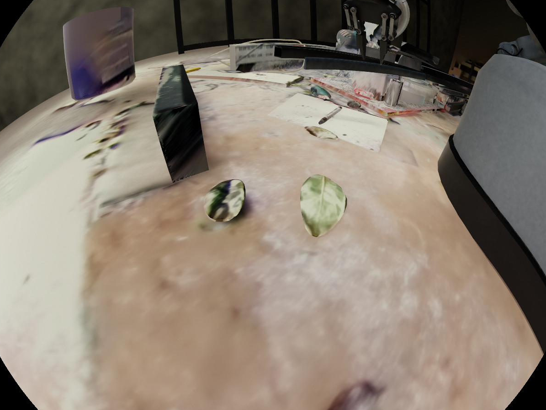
**Question:** If I'm looking through this camera, how far away is the mottled stone at (230, 204)? A rough figure will do.
**Answer:** 9 in

**Question:** Is the distance from the camera to the long black block at (177, 132) smaller than the distance from the camera to the spot at (494, 219)?
**Answer:** no

**Question:** Can you estimate how far the speckled board at (386, 110) is from the mottled stone at (230, 204)? A rough figure will do.
**Answer:** 20 in

**Question:** Now determine: the speckled board at (386, 110) or the green leaf at (320, 200), which is farther from the camera?
**Answer:** the speckled board

**Question:** Need the closer of the long dark bar at (347, 66) and the spot at (185, 135) to the camera.
**Answer:** the spot at (185, 135)

**Question:** What distance separates the spot at (375, 30) from the camera? A rough figure will do.
**Answer:** 23 in

**Question:** depth from camera for the spot at (421, 111)
A rough figure will do.
**Answer:** 22 in

**Question:** How far is the spot at (345, 54) from me, looking through this camera? A rough figure will do.
**Answer:** 15 in

